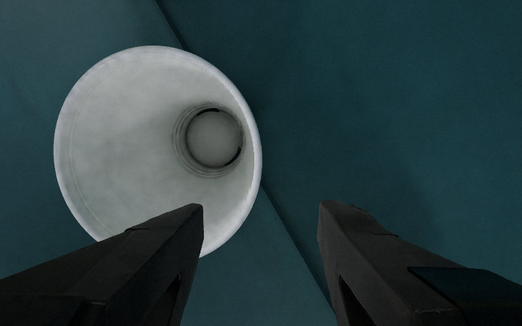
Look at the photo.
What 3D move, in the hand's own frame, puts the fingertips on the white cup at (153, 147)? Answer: It's 5 cm left, 4 cm down and 11 cm forward.
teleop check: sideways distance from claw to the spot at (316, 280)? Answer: Approximately 3 cm right.
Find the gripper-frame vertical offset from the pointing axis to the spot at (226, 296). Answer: In the end effector's frame, the vertical correction needed to align with the spot at (226, 296) is 12 cm down.
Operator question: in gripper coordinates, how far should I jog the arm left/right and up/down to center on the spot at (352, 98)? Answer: The in-plane displacement from the gripper axis to the spot at (352, 98) amounts to 4 cm right and 2 cm down.
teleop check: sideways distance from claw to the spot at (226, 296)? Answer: Approximately 2 cm left.
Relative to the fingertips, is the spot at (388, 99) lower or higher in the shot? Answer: In the shot, the spot at (388, 99) appears higher than the fingertips.
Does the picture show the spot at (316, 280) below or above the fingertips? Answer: In the picture, the spot at (316, 280) is below the fingertips.
